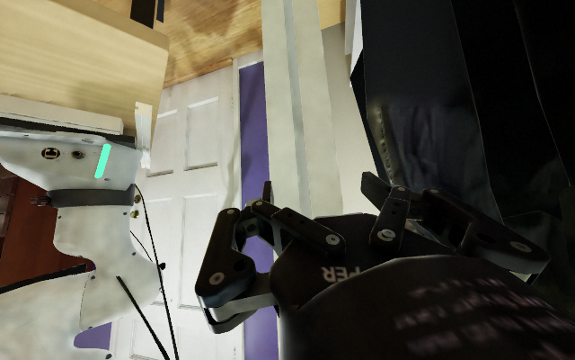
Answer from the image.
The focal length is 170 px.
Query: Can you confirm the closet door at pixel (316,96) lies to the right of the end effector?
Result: yes
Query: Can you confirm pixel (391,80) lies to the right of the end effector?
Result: yes
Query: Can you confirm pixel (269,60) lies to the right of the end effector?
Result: no
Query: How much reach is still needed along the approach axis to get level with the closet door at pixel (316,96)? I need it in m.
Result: around 0.073 meters
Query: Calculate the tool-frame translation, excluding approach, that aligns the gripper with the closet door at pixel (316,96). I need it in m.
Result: right 0.013 meters / up 0.081 meters
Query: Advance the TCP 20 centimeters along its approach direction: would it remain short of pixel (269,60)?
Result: no
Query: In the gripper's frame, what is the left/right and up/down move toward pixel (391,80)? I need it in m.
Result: right 0.228 meters / up 0.125 meters
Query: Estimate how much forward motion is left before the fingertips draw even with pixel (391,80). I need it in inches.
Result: around 10.8 inches
